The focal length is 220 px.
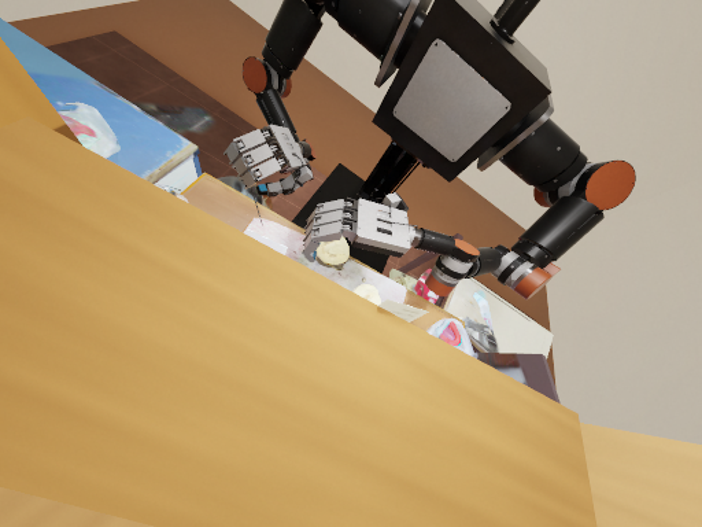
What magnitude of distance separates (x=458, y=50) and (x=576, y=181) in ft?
1.532

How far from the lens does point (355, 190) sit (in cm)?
128.4

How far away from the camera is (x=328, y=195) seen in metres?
1.186

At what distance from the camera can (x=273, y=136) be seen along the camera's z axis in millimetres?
507

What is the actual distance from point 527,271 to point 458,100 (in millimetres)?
468

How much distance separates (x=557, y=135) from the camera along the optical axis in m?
0.555

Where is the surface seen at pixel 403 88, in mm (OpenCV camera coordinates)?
(134, -444, 559)

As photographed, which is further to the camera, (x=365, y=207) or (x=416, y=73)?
(x=416, y=73)

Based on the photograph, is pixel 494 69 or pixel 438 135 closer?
pixel 494 69

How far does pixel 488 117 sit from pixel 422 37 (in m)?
0.230

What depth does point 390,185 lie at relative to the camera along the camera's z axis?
1131mm

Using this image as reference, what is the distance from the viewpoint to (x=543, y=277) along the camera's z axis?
57.0cm

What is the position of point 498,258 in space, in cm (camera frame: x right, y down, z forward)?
(40.7, -1.3, 60.8)

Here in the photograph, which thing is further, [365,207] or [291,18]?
[291,18]

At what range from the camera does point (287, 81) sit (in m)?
0.759

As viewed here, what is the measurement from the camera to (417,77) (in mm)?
529

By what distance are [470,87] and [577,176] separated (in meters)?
0.389

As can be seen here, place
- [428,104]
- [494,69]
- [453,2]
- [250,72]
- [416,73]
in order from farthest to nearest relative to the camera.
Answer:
[250,72] → [428,104] → [416,73] → [494,69] → [453,2]

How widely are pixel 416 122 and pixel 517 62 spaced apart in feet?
0.736

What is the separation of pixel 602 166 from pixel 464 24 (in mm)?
477

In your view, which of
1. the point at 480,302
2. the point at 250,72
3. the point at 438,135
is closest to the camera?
the point at 438,135

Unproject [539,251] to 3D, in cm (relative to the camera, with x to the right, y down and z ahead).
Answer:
(49.9, -3.1, 58.3)

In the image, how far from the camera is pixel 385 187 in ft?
3.764
